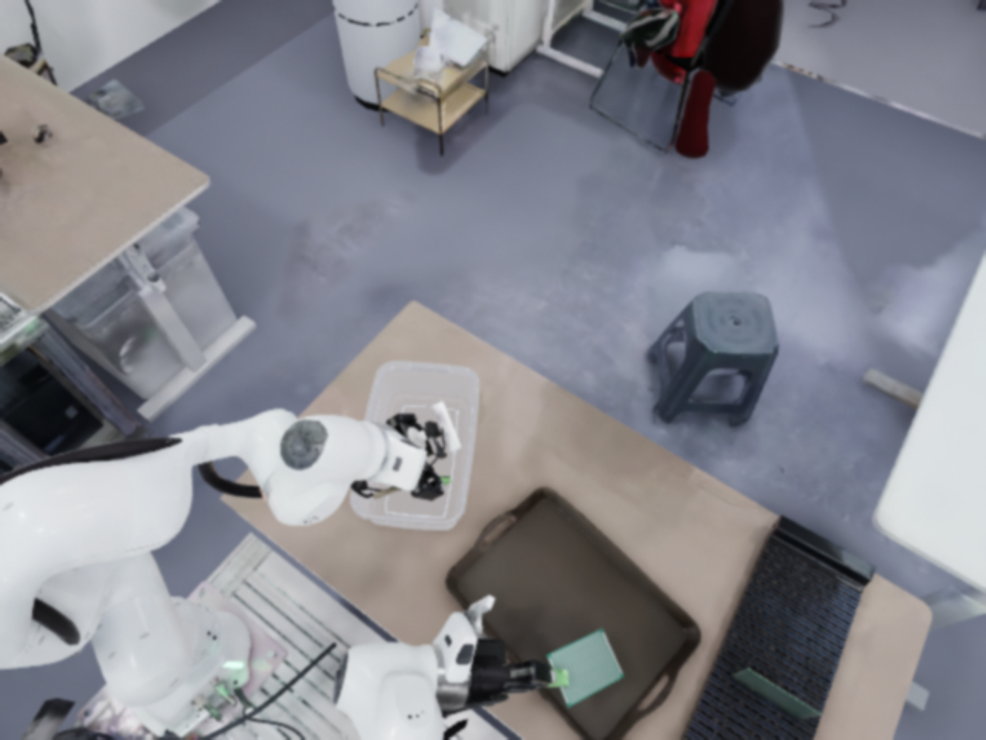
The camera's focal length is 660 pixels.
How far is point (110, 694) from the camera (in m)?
1.205
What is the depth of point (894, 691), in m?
1.122
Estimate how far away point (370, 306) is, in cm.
263.2
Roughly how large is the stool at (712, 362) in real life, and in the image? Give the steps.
Actual size ≈ 43.4 cm
Opposite edges: (710, 413), (715, 291)
Size in the image = √((715 - 710)² + (413 - 291)²) = 122 px
